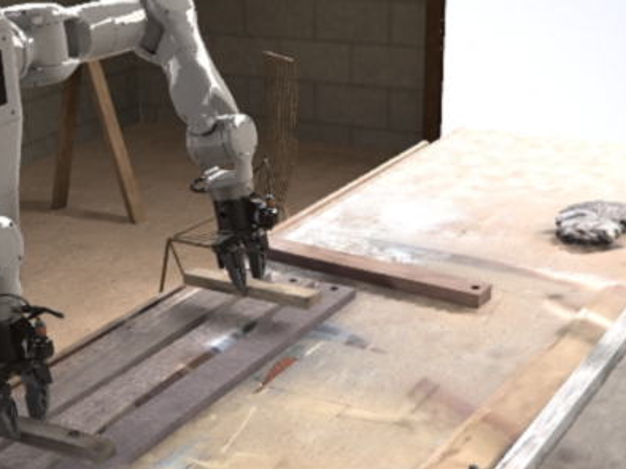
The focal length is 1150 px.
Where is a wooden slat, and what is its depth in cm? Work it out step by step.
Location: (256, 285)
Endpoints: (246, 287), (322, 301)
Span in pixels = sqrt((322 - 246)^2 + (301 - 287)^2) = 77 px
Actual span: about 13.3 cm
Depth = focal length * actual span / span in pixels = 1150 * 13.3 / 77 = 198.6 cm
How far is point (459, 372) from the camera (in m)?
1.781
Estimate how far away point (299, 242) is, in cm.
227.4
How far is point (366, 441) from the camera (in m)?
1.602
